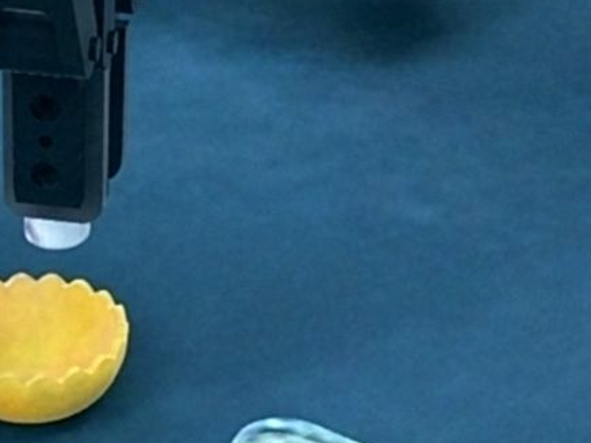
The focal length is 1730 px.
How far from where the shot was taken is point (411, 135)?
0.572 m

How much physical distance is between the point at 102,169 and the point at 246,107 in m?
0.216

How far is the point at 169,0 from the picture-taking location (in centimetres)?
66.1

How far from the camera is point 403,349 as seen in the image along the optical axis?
18.11 inches

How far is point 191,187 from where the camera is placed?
530 millimetres

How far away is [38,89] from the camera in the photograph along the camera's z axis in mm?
354

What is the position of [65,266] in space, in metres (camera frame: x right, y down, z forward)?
(-0.064, 0.013, 0.484)

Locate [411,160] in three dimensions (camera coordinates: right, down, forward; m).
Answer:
(0.037, -0.020, 0.556)

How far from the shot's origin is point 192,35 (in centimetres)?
63.3

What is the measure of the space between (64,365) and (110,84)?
98 mm

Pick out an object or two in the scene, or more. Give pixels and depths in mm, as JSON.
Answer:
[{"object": "yellow scalloped cup", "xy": [38, 362], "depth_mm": 438}]

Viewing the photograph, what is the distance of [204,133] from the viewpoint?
56.3 cm

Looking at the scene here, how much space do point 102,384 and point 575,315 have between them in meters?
0.140

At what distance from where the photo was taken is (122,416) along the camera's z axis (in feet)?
1.394
